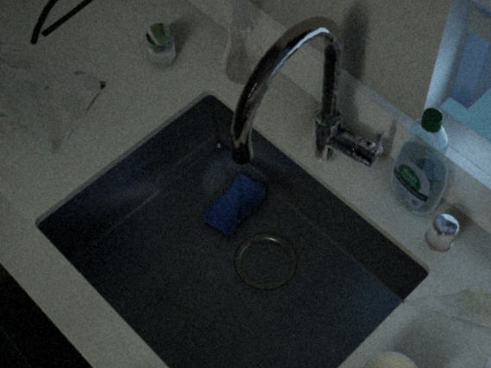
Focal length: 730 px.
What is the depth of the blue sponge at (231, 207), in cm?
151.9
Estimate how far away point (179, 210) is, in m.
1.453
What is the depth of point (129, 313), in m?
1.343
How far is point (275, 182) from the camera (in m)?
1.438
